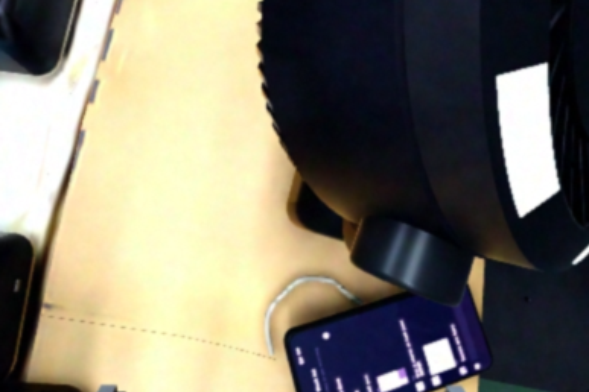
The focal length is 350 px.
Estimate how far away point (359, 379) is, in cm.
26.9
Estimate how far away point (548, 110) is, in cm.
7.7
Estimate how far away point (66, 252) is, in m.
0.312
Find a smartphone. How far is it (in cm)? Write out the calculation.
Location: (337, 353)
Edges: (289, 363), (471, 294)
Span in pixels = √((471 − 289)² + (363 − 294)²) = 195 px
True span ≈ 16.2 cm
Depth = focal length × true span ÷ span in pixels = 350 × 16.2 ÷ 195 = 29.1 cm
